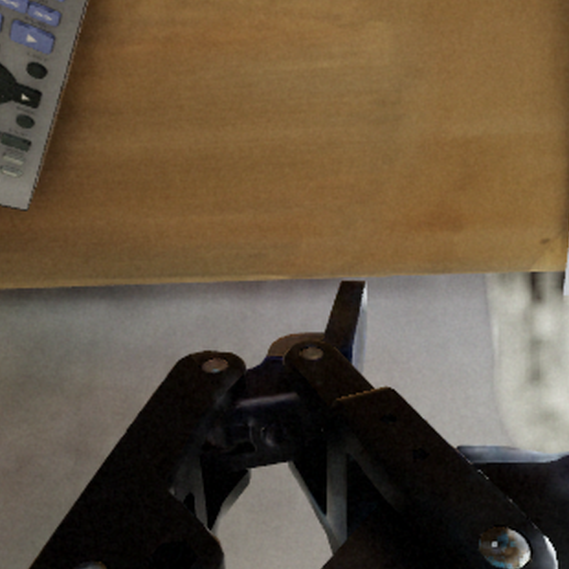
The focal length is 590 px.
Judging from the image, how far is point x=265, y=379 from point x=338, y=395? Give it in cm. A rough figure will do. Looks like 2 centimeters.
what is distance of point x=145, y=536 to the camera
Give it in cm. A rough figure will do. About 8 centimeters.
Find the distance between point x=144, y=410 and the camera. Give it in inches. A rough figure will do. Estimated at 4 inches.
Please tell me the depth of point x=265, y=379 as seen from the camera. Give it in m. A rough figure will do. The depth is 0.12 meters.
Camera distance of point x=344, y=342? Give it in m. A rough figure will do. Estimated at 0.13 meters.
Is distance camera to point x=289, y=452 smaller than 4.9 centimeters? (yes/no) no
